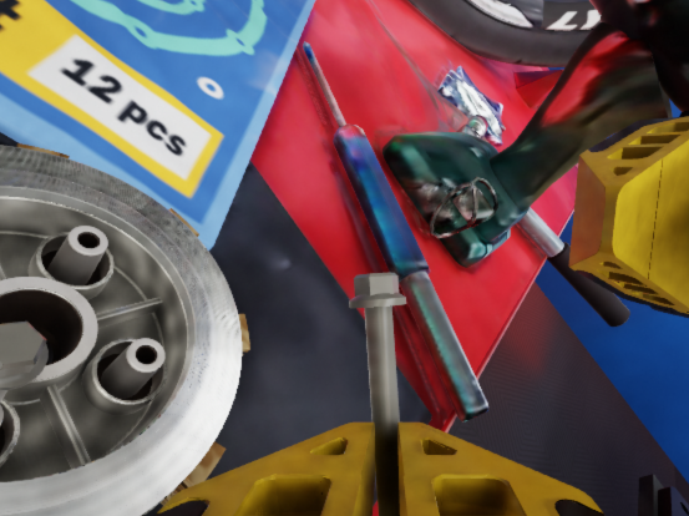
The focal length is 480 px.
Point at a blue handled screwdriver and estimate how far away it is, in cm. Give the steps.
Pixel: (359, 148)
Opposite edges: (373, 237), (407, 221)
Span in pixels = sqrt((407 - 373)^2 + (237 - 221)^2) = 38 px
Actual span: about 2.2 cm
Depth = focal length * actual span / span in pixels = 480 * 2.2 / 38 = 27.8 cm
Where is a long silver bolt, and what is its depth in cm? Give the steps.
Pixel: (378, 327)
Opposite edges: (377, 273), (377, 509)
Span in pixels = 509 - 273 = 236 px
Actual span: about 4.6 cm
Depth = focal length * actual span / span in pixels = 480 * 4.6 / 236 = 9.4 cm
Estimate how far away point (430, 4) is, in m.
0.636
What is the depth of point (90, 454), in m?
0.127
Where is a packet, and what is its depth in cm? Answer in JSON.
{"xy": [467, 94], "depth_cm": 54.1}
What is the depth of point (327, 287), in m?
0.241
